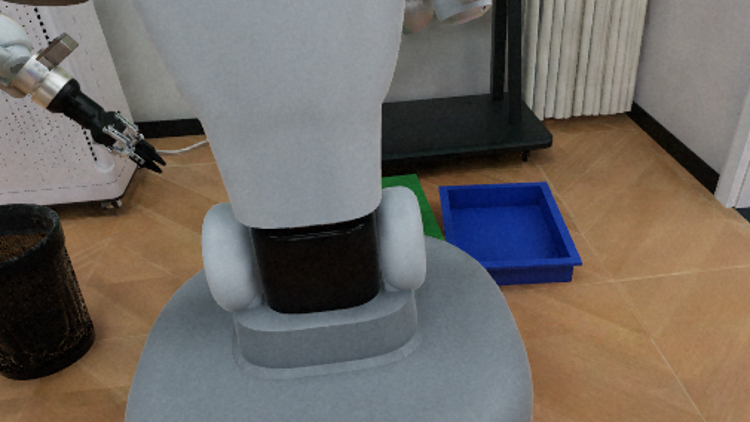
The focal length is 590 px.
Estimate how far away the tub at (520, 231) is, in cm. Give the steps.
Physical size ≈ 29.6 cm
Edges: (445, 237), (568, 231)
Apparent size = √((568 - 445)² + (237 - 231)²) = 123 px
Depth = focal length · physical size / apparent size = 590 · 29.6 / 123 = 142.0 cm
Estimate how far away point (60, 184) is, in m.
1.524
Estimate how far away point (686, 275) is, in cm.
138.2
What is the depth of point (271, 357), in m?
0.753
